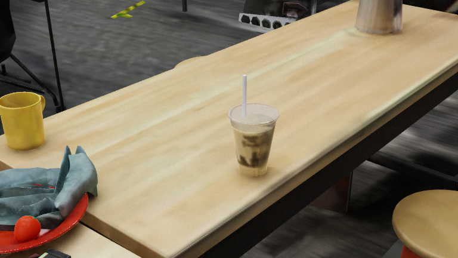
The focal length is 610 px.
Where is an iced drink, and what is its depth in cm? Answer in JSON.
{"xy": [261, 119], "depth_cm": 116.9}
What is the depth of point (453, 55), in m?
1.876
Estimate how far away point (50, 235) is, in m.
1.007
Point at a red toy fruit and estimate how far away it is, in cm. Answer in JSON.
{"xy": [22, 229], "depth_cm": 100.1}
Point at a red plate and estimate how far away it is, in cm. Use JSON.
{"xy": [74, 218], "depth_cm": 104.3}
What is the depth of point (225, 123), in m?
1.441
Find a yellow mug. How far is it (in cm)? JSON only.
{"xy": [18, 114], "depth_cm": 127.0}
